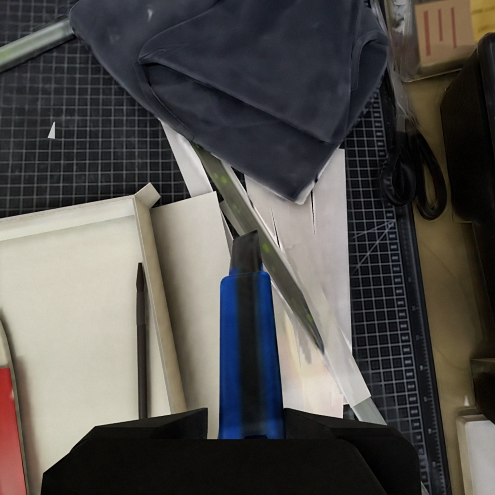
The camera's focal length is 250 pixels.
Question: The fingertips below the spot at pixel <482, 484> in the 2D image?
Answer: No.

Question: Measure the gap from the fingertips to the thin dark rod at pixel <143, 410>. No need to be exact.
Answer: 10 centimeters from the fingertips.

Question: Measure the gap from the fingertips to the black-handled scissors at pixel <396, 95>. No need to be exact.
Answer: 30 centimeters from the fingertips.

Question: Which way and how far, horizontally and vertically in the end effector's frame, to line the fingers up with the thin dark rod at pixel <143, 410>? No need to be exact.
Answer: The gripper should go 8 centimeters to the left and 2 centimeters down.

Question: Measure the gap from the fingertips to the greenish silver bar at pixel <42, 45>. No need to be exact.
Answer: 33 centimeters from the fingertips.

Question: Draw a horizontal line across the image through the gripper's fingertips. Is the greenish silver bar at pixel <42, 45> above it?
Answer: Yes.

